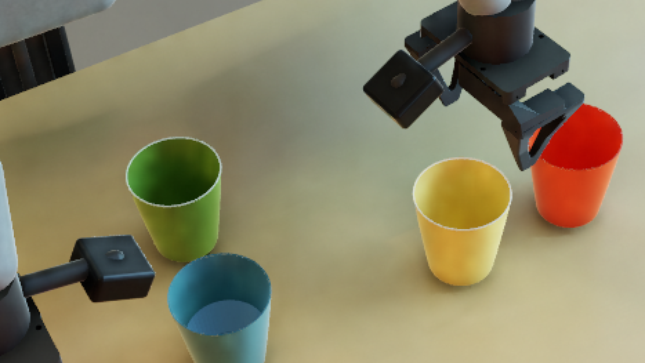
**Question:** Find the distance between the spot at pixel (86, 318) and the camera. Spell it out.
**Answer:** one thousand one hundred thirty-four millimetres

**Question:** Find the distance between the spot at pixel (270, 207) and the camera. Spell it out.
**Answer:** one thousand two hundred five millimetres

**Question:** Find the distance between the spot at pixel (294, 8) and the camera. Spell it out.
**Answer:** one thousand three hundred eighty-five millimetres

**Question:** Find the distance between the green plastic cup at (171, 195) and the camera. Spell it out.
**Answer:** one thousand one hundred eighty-seven millimetres

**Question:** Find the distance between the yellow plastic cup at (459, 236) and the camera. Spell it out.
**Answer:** one thousand seventy millimetres

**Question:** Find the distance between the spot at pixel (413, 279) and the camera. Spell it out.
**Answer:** one thousand one hundred forty-two millimetres

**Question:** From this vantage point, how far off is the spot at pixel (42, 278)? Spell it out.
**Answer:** eight hundred sixty-nine millimetres

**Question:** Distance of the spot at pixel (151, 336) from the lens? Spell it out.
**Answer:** one thousand one hundred eighteen millimetres

